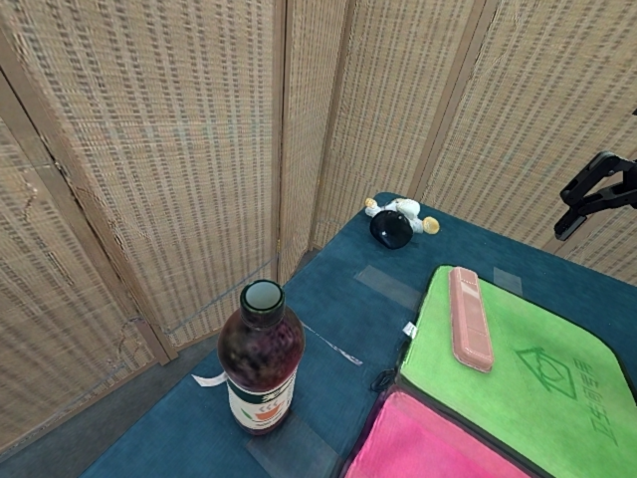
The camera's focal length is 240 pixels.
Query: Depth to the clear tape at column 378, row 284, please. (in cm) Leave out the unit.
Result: 44.2
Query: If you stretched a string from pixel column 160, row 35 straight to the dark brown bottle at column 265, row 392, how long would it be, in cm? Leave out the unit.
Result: 61.7
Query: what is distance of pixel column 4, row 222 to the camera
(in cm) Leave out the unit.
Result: 45.4
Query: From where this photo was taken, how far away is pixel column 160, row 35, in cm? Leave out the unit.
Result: 45.0
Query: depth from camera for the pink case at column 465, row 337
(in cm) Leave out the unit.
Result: 34.6
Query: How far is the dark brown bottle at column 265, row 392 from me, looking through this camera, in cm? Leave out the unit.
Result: 18.0
